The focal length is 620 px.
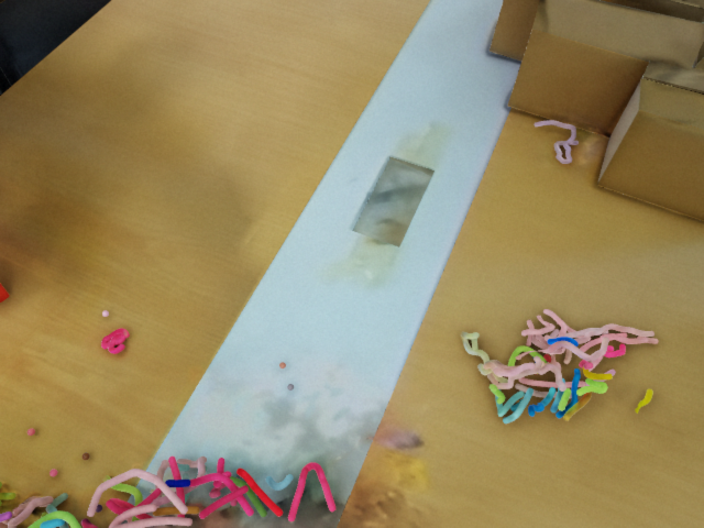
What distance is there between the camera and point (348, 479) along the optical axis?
61.8cm

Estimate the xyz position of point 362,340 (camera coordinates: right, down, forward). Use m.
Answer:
(0.012, 0.088, 0.709)

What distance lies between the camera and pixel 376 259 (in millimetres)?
776

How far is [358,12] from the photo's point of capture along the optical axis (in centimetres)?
108.1

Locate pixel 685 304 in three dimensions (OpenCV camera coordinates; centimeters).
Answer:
(41.3, 5.0, 76.1)

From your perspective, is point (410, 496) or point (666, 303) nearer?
point (410, 496)

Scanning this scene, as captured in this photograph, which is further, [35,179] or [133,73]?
[133,73]

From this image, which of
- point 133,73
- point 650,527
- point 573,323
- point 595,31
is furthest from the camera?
point 133,73

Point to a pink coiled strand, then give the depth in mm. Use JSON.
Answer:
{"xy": [116, 337], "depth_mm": 688}

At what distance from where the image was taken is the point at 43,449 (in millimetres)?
619

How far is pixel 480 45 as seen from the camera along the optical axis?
1044mm

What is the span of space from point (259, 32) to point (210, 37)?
0.264 feet

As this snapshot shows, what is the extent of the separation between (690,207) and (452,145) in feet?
1.087

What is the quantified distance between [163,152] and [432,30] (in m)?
0.513

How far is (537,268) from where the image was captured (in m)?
0.781

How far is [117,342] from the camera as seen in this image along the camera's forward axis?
2.245ft

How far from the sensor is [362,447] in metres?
0.637

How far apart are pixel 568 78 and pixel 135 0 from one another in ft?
2.410
